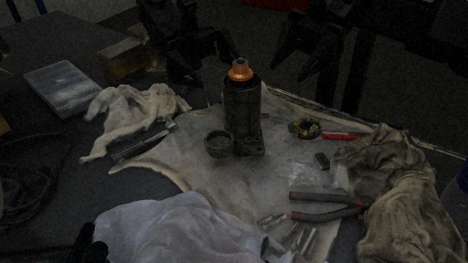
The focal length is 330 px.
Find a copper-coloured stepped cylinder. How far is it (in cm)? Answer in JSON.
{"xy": [246, 79], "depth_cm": 50.6}
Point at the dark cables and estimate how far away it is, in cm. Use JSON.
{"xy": [3, 223], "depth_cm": 49.3}
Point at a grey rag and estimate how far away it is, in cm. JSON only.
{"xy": [397, 166], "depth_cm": 48.8}
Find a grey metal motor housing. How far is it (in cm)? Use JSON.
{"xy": [244, 134], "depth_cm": 55.6}
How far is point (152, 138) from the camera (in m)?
0.629
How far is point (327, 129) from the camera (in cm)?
65.0
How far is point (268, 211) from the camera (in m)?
0.504
